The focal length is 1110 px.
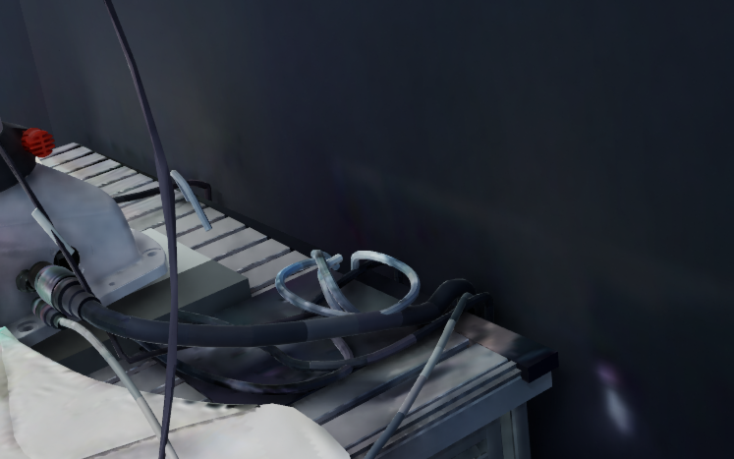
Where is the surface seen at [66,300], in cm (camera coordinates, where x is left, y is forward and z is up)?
(20.4, 74.0, -4.8)

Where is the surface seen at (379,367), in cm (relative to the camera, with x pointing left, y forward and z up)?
(-0.9, 77.5, -9.6)

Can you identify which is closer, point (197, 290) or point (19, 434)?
point (19, 434)

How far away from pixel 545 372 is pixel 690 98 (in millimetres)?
217

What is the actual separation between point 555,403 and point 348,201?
251mm

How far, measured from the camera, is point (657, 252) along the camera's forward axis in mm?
698

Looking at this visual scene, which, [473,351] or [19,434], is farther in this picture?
[473,351]

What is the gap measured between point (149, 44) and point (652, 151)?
641mm

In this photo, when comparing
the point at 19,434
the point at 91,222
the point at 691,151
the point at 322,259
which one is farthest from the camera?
the point at 91,222

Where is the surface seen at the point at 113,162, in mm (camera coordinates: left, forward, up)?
(293, 1267, 78)

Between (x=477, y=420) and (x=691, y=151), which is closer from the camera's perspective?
(x=691, y=151)

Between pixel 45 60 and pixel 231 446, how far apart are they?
0.88 metres

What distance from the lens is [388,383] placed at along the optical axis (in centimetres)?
75.7

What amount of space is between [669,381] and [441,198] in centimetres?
21.9

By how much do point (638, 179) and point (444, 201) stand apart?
7.51 inches

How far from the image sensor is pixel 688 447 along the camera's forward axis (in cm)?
73.7

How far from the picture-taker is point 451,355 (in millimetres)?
794

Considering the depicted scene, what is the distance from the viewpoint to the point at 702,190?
655mm

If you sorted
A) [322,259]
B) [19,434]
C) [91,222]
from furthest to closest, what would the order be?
1. [91,222]
2. [322,259]
3. [19,434]

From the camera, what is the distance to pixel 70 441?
0.70m

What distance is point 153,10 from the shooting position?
1.12 metres

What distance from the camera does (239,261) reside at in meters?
0.97

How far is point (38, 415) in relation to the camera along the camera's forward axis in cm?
72.5
